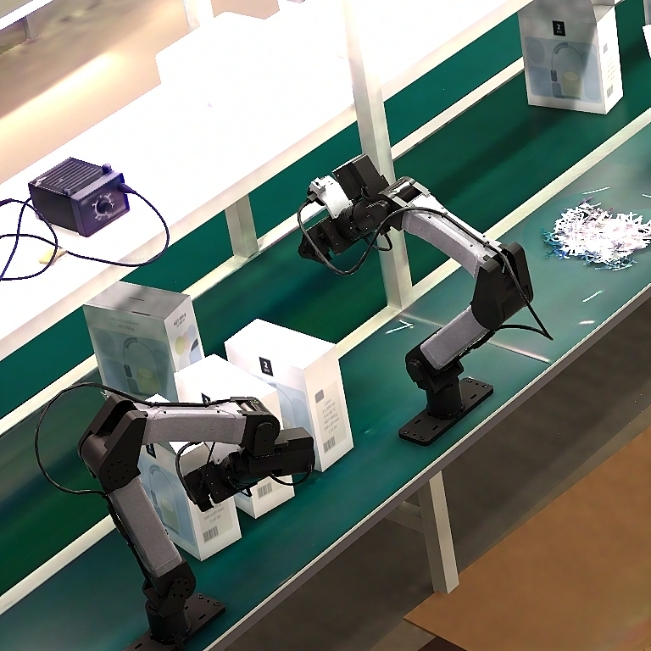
### depth of the black soldering station at <82, 191>
a) 643 cm
b) 190 cm
c) 428 cm
d) 285 cm
c) 428 cm

### how far the white open container at <236, 41> from point <612, 365>
a) 227 cm
b) 94 cm
c) 146 cm
c) 146 cm

### Tell me the distance from the viewpoint to point <287, 254>.
a) 2184 cm
b) 245 cm
c) 1054 cm
d) 508 cm
d) 508 cm

### Work out how far the white open container at <236, 41> is from the camera's viewpoint.
a) 185 cm
b) 482 cm
c) 777 cm
d) 298 cm
b) 482 cm

